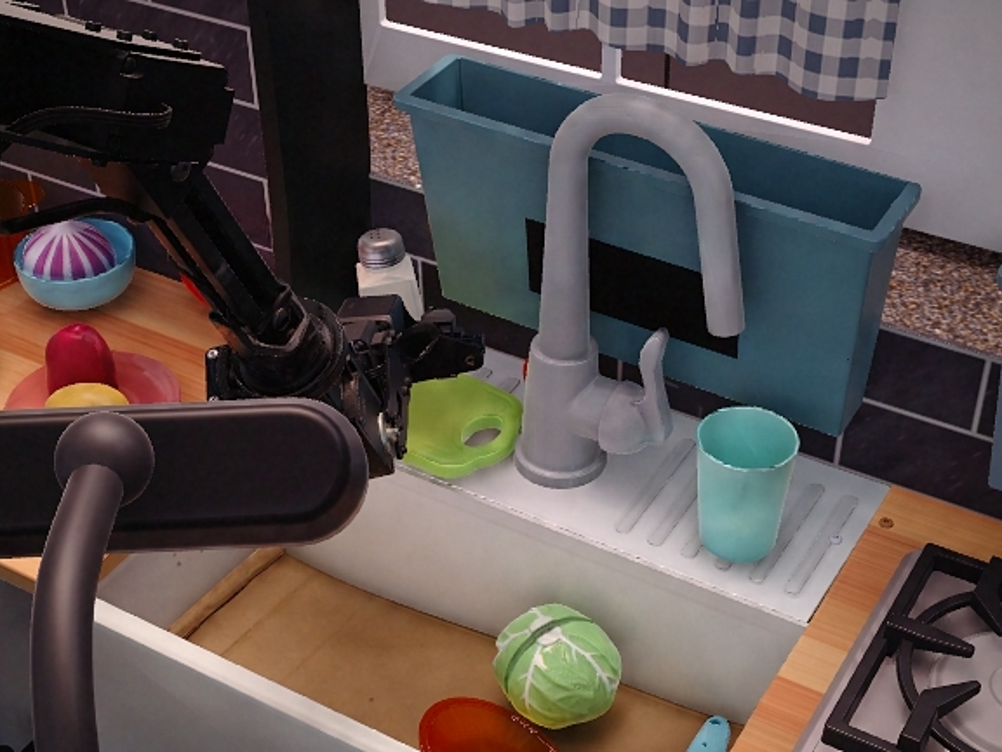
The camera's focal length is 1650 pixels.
Q: Edge to edge, how wide is the teal cup near (743, 449) in centimetres?
A: 4.4 cm
Q: Let me know the length of the teal cup near (743, 449). Report lengths in centimetres.
A: 7.7 cm
Q: How far is the tap spout near (696, 159) from me, looking through this camera in centimetres?
A: 72.3 cm
Q: Depth reading at the tap lever near (625, 429) in centimetres?
A: 82.3 cm
